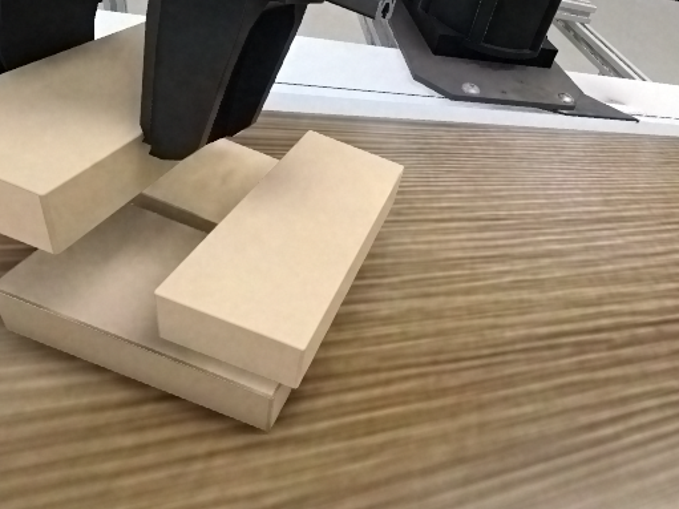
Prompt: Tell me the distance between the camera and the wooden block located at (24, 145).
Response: 9.2 cm

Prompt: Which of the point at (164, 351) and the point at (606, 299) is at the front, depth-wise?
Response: the point at (164, 351)

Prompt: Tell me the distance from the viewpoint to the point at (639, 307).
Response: 14.4 cm

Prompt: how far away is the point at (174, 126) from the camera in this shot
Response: 9.3 cm

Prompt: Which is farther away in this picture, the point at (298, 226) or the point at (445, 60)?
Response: the point at (445, 60)

